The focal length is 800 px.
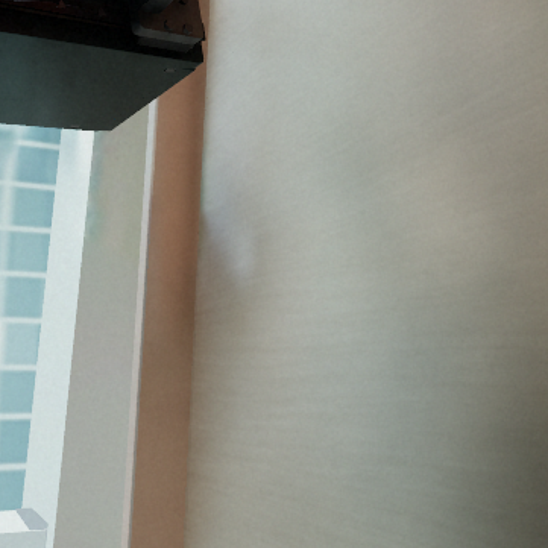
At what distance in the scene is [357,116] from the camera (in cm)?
73.7

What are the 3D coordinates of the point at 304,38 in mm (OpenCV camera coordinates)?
(33, -256, 857)

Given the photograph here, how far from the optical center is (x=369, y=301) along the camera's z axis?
694mm

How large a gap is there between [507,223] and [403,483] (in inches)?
8.83

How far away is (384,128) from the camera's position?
691 millimetres

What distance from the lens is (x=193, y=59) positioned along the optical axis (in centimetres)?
31.6

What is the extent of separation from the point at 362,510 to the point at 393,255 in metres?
0.213

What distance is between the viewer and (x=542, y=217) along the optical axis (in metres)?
0.506

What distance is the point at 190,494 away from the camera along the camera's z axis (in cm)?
105.8

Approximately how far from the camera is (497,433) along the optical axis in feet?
1.752

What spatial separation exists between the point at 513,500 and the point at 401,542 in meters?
0.138

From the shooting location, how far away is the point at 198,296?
1097mm

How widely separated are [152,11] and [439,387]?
0.392m

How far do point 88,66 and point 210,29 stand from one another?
2.916 feet

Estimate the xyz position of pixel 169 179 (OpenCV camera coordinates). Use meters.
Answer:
(-0.147, -0.135, 1.150)

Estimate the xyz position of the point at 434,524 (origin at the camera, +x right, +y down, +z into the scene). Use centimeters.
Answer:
(11.7, 18.0, 59.0)

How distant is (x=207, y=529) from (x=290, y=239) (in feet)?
1.254

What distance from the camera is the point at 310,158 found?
0.820 m
